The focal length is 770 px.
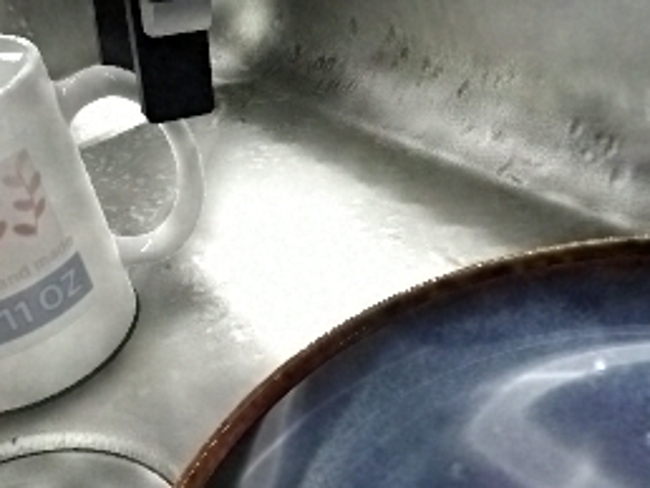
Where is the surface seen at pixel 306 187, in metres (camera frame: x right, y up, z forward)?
(-0.008, 0.023, 0.329)

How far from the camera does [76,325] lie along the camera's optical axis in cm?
24.2

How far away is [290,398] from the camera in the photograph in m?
0.191

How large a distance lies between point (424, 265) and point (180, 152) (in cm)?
9.3

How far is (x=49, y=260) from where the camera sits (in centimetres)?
22.8

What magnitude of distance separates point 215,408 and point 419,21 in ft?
0.693

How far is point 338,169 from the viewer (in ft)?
1.105

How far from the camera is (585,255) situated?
213 millimetres

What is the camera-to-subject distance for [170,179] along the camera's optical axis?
0.355 metres

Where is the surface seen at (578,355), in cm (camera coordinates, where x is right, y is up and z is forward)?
(6.5, -2.9, 19.8)

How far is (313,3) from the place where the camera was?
418 mm

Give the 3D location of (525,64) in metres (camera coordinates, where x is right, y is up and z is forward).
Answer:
(0.081, 0.072, 0.319)

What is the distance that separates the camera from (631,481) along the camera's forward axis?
0.541 feet

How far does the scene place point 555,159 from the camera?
30.0 cm
